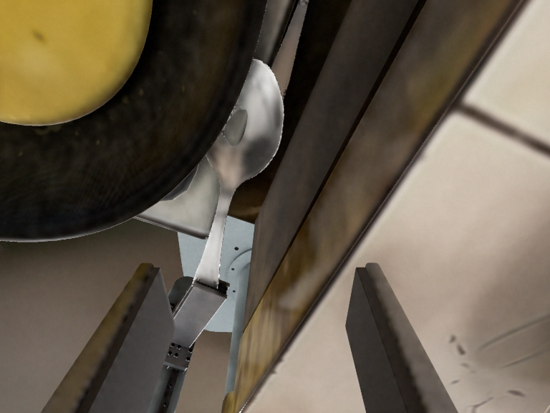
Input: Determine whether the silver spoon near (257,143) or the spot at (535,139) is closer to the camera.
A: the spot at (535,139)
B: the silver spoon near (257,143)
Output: A
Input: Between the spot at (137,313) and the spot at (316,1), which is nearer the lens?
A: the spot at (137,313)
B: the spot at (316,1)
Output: A
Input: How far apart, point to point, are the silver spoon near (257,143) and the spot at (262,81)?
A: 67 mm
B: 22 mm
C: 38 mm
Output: C
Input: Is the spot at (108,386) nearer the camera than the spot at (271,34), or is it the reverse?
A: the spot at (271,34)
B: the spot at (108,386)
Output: B
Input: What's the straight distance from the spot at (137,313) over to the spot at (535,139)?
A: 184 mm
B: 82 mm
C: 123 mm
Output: C
